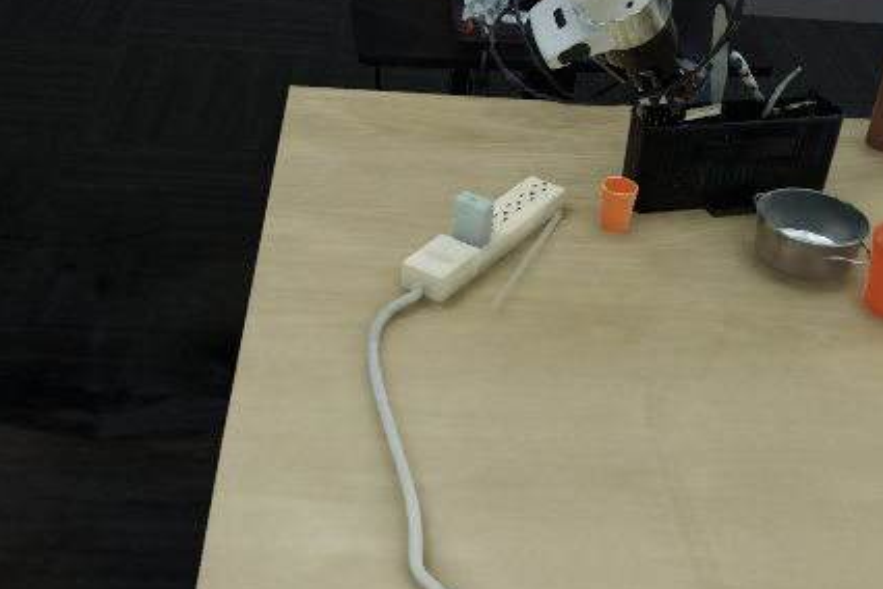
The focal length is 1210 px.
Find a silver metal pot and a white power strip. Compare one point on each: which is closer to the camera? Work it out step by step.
Silver metal pot: at (813, 235), depth ≈ 138.2 cm
White power strip: at (444, 274), depth ≈ 119.2 cm
Compare the depths: 119.2 < 138.2
Closer: white power strip
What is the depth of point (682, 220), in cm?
139.5
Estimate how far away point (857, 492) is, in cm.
102.8
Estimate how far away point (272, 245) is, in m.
1.273
